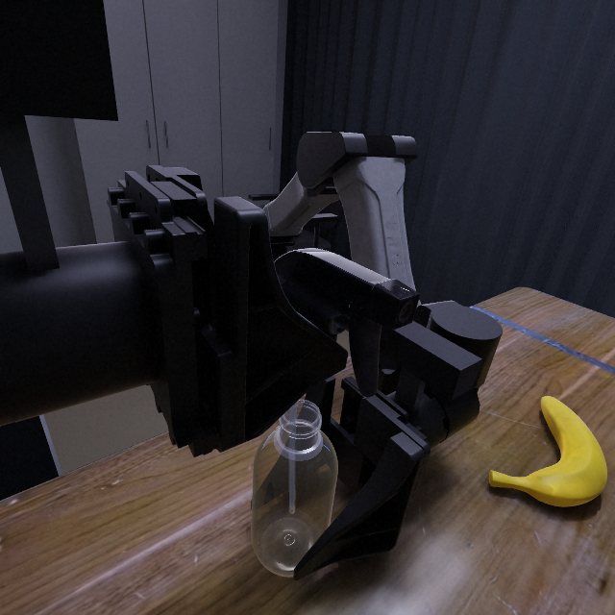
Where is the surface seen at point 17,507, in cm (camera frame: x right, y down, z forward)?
(-23.8, 16.4, 30.7)

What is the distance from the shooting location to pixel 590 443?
370 mm

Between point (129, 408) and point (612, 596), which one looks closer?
point (612, 596)

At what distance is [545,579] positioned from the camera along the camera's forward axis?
0.942ft

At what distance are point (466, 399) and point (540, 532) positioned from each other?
0.126 meters

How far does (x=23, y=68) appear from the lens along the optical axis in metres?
0.070

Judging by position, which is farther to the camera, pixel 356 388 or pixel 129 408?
pixel 129 408

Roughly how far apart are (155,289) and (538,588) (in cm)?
35.1

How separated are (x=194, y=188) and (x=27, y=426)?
1.860 feet

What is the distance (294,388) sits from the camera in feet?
0.622

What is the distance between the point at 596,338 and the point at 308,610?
64.6cm

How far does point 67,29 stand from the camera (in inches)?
2.78

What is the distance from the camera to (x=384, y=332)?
0.943 ft

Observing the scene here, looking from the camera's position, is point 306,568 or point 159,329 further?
point 306,568

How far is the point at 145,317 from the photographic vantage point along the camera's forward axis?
125mm

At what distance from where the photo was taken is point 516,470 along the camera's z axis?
0.379 metres

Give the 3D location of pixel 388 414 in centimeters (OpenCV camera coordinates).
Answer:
(5.8, 7.6, 26.6)

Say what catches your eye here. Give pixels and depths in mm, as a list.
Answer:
- yellow toy banana (558, 490): 332 mm
- clear spray bottle (298, 485): 227 mm
